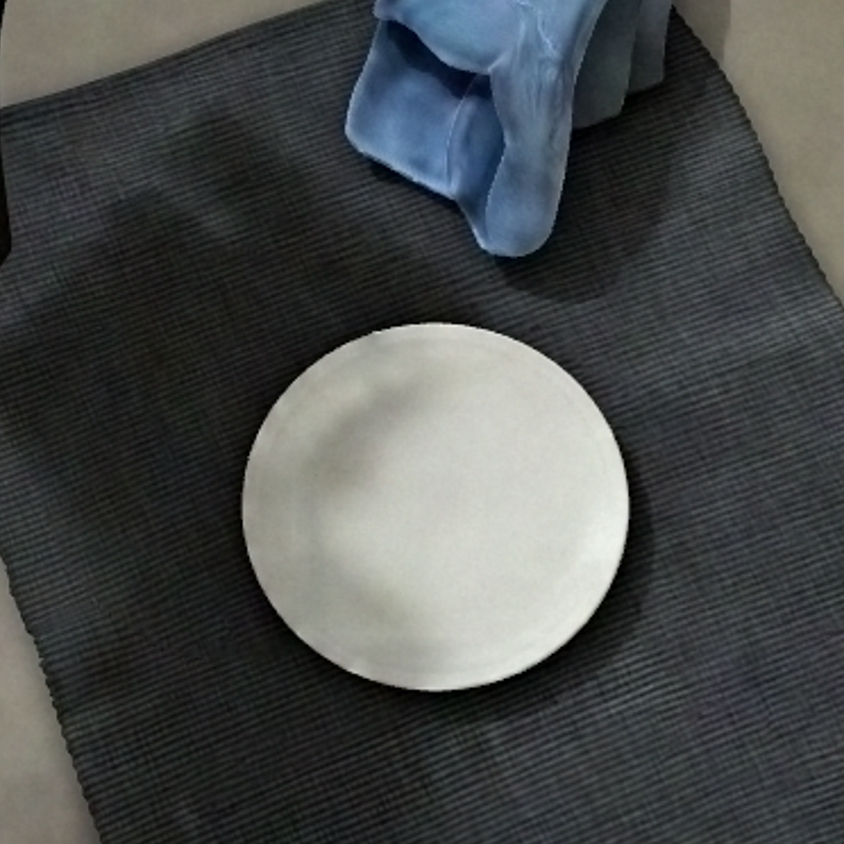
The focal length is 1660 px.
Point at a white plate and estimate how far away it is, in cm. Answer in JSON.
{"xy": [445, 561], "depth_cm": 60.0}
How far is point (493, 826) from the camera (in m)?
0.582
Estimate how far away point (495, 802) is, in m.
0.585
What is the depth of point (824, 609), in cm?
61.3
